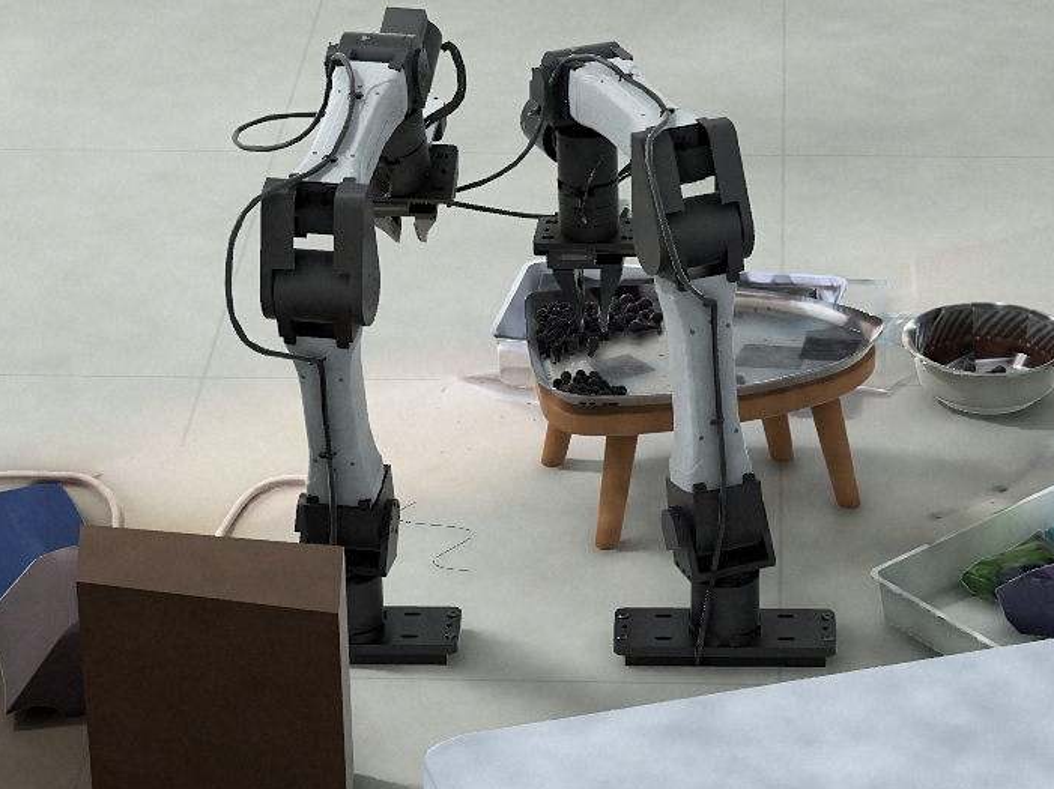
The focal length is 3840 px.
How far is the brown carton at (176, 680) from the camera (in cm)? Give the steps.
Actual size ~ 23.3 cm
Opposite edges: (82, 673), (350, 693)
Size in pixels = sqrt((350 - 82)**2 + (693 - 673)**2) = 269 px
Depth = focal length * actual size / size in pixels = 3840 * 23.3 / 269 = 332.6 cm
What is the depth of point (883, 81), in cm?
470.6
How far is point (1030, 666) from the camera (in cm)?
266.1
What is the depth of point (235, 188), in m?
4.446
